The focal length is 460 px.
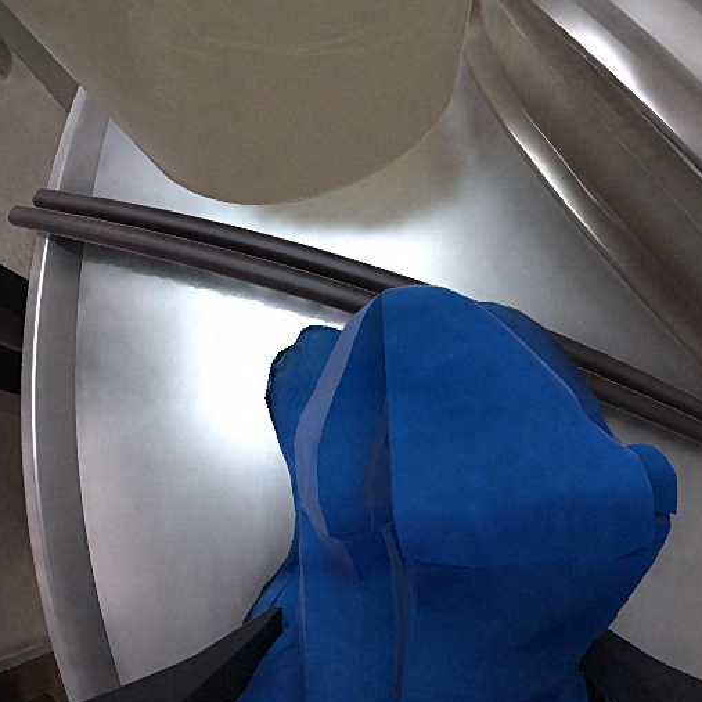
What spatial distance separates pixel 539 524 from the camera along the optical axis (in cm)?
5.6

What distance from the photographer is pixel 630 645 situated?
59mm

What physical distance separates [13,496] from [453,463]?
105.1 cm

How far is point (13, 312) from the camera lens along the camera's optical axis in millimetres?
437

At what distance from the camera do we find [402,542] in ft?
0.20

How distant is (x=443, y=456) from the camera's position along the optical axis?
0.06 meters

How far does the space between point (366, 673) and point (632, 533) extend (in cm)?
5.0

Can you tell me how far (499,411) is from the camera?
5.8cm

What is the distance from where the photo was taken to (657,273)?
12.2 cm

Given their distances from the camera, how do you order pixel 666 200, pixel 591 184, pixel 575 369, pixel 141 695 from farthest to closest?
pixel 591 184
pixel 666 200
pixel 575 369
pixel 141 695

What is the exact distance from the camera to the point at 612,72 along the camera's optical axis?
0.08 m

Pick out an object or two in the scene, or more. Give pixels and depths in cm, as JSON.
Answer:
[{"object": "blue cloth", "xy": [468, 550], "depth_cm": 5.7}, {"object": "dark chopstick", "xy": [104, 230], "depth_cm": 13.9}]

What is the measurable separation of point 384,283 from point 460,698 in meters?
0.10

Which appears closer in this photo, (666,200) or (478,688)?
(478,688)

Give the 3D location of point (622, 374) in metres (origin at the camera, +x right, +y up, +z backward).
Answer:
(0.074, -0.004, -0.109)

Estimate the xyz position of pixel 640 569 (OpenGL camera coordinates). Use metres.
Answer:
(0.048, -0.036, -0.059)

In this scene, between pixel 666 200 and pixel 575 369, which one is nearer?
pixel 575 369
